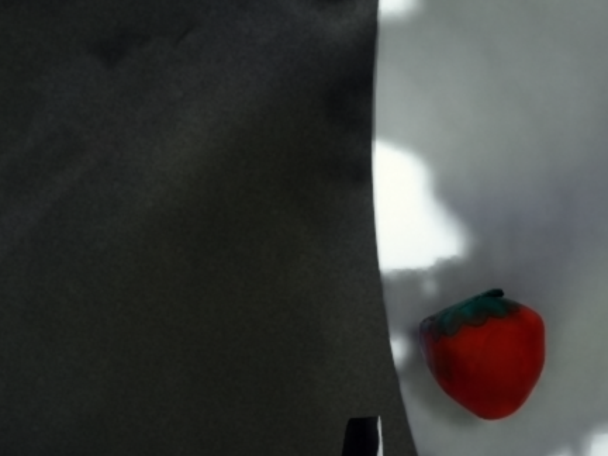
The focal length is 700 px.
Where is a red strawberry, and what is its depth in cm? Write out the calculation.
Pixel: (486, 341)
Endpoints: (465, 299), (516, 412)
Apparent size = √((516 - 465)² + (412 - 299)²) = 124 px
Real size ≈ 4.9 cm
Distance from the camera = focal length × real size / apparent size = 700 × 4.9 / 124 = 27.7 cm
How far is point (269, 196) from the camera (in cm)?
101.8
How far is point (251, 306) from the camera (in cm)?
105.1
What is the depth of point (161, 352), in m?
1.066
